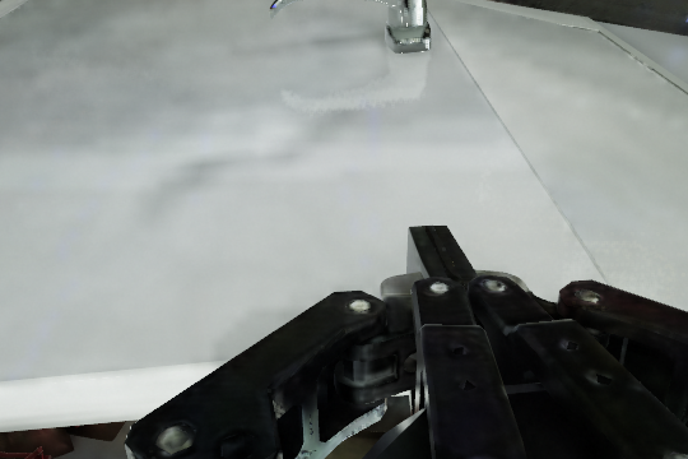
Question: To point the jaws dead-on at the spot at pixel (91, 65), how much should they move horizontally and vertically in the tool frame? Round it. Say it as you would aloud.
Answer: eight inches to the left and one inch up

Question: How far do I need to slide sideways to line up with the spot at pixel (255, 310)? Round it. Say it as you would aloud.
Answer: two inches to the left

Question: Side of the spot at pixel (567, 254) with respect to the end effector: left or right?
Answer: right

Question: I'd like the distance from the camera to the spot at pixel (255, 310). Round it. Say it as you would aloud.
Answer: eight inches

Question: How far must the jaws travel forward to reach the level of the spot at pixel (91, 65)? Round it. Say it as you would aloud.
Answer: twelve inches

